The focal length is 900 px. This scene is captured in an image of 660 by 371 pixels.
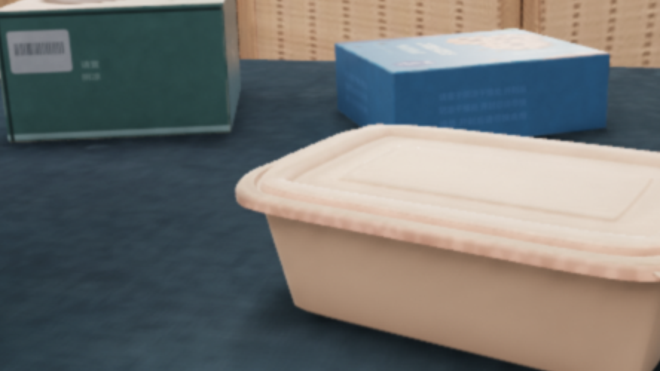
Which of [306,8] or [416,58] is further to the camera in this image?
[306,8]

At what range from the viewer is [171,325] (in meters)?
0.364

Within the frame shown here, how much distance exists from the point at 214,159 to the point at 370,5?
83.2cm

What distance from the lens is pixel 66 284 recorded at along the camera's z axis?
1.339 ft

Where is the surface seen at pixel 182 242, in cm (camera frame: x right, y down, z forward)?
(-7.4, 2.9, 45.3)

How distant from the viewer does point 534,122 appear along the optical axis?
0.617m

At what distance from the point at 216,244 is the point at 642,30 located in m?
0.808

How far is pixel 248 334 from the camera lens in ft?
1.163

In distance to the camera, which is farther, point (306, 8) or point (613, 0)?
point (306, 8)

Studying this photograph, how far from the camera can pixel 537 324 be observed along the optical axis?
304mm

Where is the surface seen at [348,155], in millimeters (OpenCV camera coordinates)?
(8, -13, 393)

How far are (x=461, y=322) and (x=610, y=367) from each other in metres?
0.053

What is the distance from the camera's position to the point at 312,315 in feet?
1.210

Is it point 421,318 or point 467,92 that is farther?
point 467,92

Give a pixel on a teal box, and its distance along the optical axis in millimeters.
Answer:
[103, 77], 644 millimeters

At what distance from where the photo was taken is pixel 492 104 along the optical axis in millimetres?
605

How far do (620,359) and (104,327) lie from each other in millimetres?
199

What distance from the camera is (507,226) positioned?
0.294 metres
